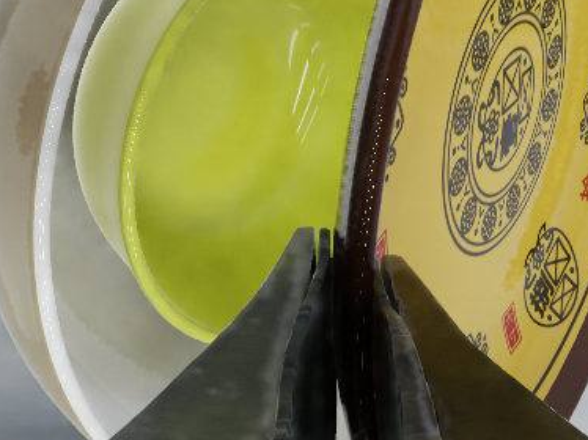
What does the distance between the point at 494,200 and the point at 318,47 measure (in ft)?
0.425

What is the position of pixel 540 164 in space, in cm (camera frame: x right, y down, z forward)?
(5.1, -1.1, 21.4)

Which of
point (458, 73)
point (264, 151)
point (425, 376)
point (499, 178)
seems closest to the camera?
point (425, 376)

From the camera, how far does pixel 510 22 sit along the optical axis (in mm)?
182

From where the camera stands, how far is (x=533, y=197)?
0.709 feet

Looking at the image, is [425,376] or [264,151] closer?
[425,376]

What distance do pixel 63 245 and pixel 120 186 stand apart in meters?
0.057

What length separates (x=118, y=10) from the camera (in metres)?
0.252

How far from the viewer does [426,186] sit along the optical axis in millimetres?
169

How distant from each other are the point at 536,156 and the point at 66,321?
128 mm

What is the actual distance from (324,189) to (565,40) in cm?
12.5

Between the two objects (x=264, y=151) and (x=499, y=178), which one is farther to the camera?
(x=264, y=151)

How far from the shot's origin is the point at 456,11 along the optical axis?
162 mm

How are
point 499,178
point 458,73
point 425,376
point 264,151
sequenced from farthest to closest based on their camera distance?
point 264,151
point 499,178
point 458,73
point 425,376

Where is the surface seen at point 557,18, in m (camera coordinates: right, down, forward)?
(0.051, -0.039, 0.202)

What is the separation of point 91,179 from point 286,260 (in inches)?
5.16

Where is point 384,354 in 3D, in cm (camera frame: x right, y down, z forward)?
(1.0, 1.5, 12.0)

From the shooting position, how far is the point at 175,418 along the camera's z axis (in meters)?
0.087

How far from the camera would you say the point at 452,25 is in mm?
162

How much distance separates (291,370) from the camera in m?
0.101

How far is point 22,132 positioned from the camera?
0.612 ft

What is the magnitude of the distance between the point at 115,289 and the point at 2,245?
0.098m
